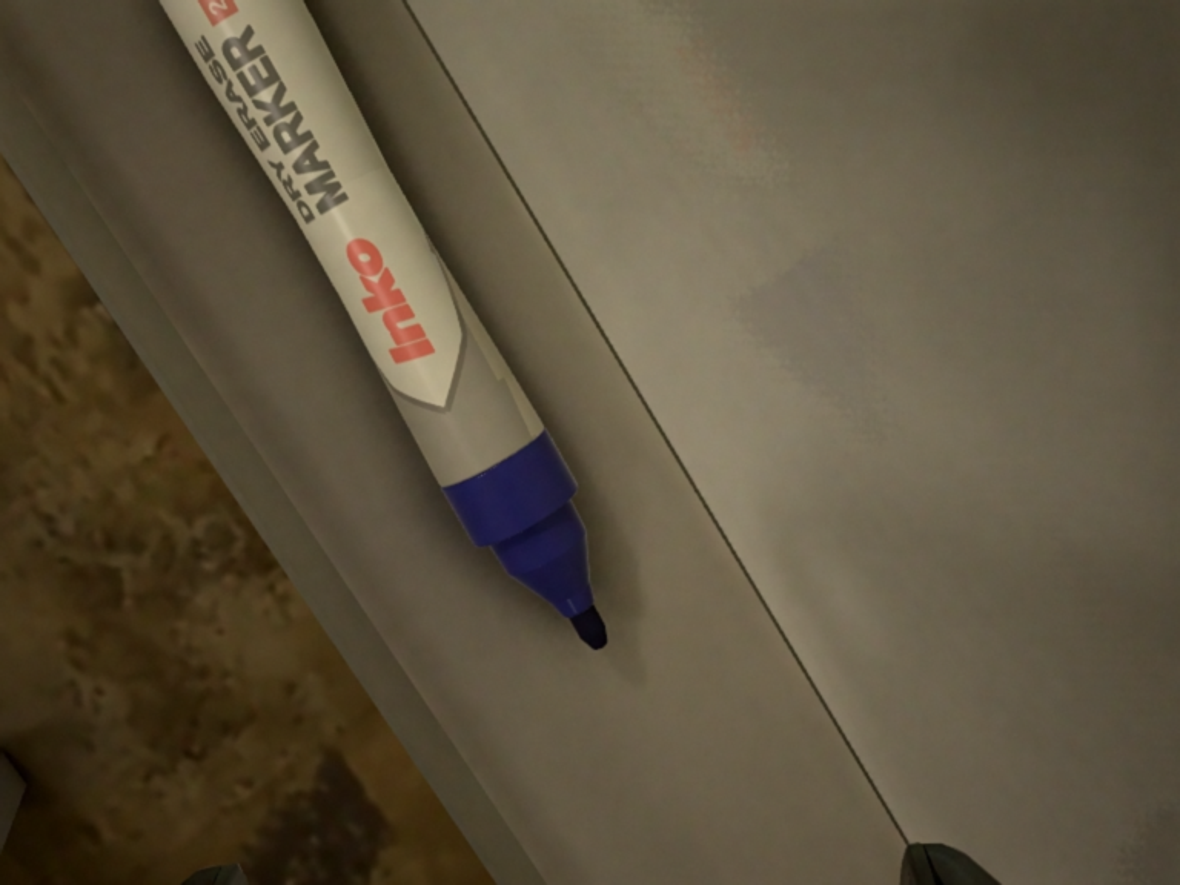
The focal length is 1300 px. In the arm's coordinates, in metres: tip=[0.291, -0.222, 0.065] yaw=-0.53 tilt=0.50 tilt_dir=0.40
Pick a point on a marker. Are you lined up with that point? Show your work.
Marker: at (258, 68)
Going straight down, the gripper lands at: (375, 685)
Gap right in the picture ≈ -0.013 m
Gap up in the picture ≈ 0.083 m
Picture right, in the arm's axes = (cos(yaw), sin(yaw)) = (cos(-0.53), sin(-0.53)) = (0.863, -0.506)
Picture up, in the arm's axes = (-sin(yaw), cos(yaw)) = (0.506, 0.863)
Move = gap right × picture right + gap up × picture up = -0.013 × (0.863, -0.506) + 0.083 × (0.506, 0.863) = (0.031, 0.078) m
Target = tip + move = (0.291, -0.222) + (0.031, 0.078) = (0.322, -0.144) m
Length of the move = √(0.031² + 0.078²) = 0.084 m
Lined up (within 0.02 m)? 0.084 ≥ 0.02, so no
